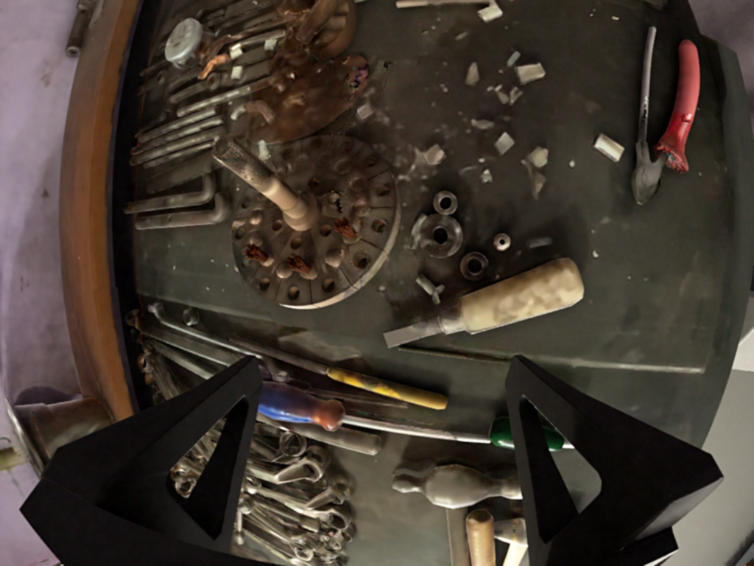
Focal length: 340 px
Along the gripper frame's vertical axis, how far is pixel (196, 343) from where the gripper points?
down 14.2 centimeters
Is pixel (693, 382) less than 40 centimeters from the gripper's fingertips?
yes
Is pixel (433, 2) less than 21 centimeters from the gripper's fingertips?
no
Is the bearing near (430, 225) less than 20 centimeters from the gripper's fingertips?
yes
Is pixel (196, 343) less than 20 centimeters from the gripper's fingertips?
no
